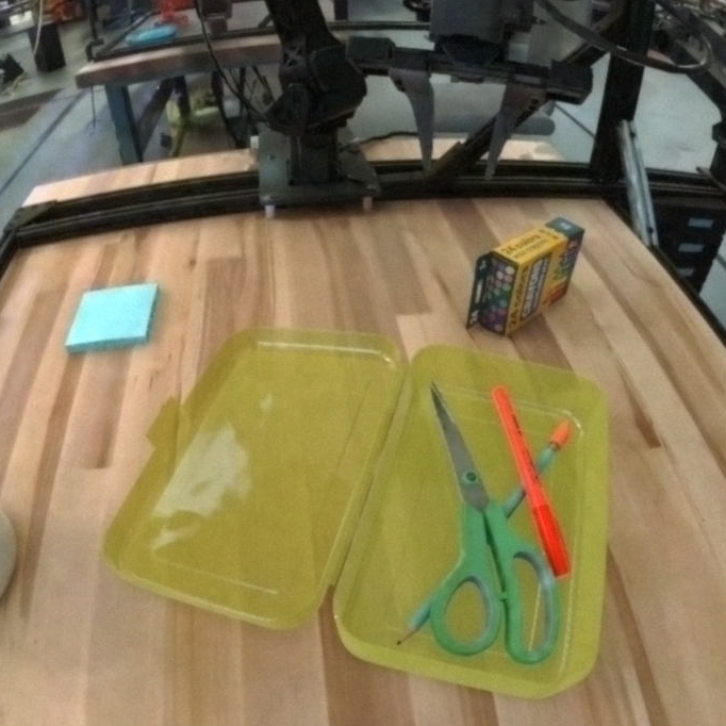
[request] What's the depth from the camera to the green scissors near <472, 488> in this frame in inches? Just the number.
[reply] 12.7
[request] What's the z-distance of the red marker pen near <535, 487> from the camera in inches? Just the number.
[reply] 12.7
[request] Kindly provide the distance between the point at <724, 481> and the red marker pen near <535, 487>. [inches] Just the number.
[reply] 6.6
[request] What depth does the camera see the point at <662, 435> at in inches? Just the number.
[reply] 14.9
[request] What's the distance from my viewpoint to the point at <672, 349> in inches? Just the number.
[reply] 17.7
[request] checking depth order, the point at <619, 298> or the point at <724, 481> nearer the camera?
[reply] point at <724, 481>
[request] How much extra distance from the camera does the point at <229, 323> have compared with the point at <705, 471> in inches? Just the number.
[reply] 4.1
